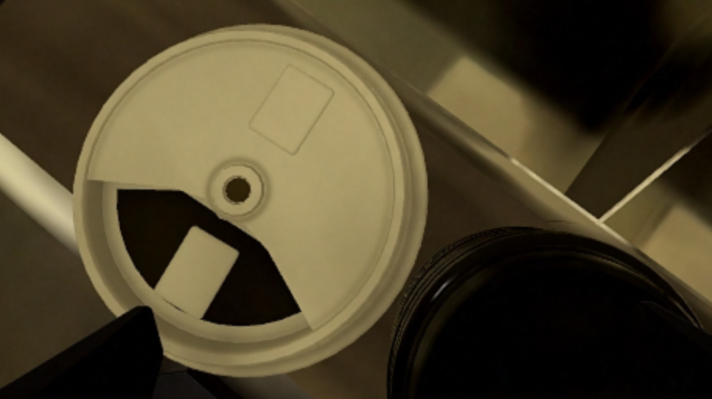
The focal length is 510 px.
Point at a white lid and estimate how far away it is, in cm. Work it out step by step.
Location: (347, 143)
Opposite edges: (116, 90), (388, 307)
Apparent span = √((388 − 116)² + (307 − 90)²) = 348 px
Real span ≈ 8.7 cm
Depth = focal length × real span ÷ apparent span = 510 × 8.7 ÷ 348 = 12.8 cm
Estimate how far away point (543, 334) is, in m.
0.14
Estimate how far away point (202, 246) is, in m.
0.13
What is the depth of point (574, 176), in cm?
20.3
